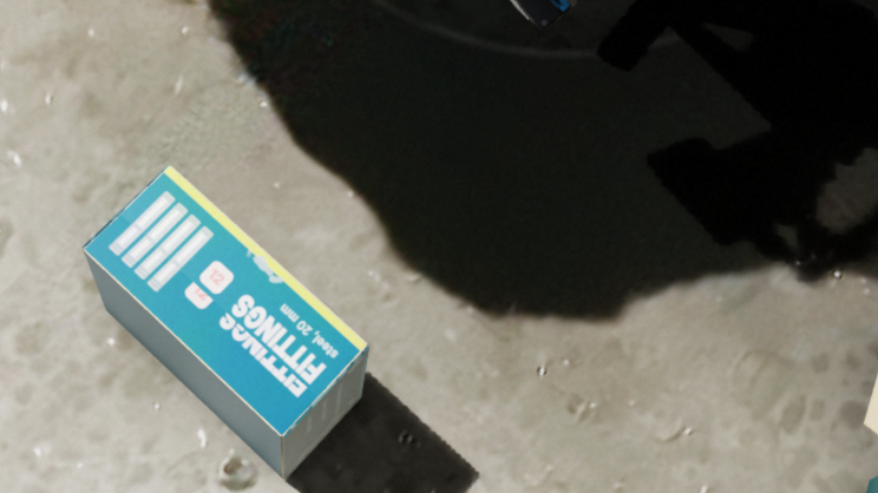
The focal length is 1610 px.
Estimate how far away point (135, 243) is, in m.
0.801
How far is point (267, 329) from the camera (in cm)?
78.5
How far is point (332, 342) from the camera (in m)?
0.783
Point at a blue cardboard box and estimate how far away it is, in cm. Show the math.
Location: (299, 370)
Edge pixels: (117, 213), (337, 423)
Size in pixels = √((337 − 117)² + (423 − 213)²) = 304 px
Actual size ≈ 16.0 cm
Distance = focal length × actual size ÷ size in pixels = 1610 × 16.0 ÷ 304 = 84.7 cm
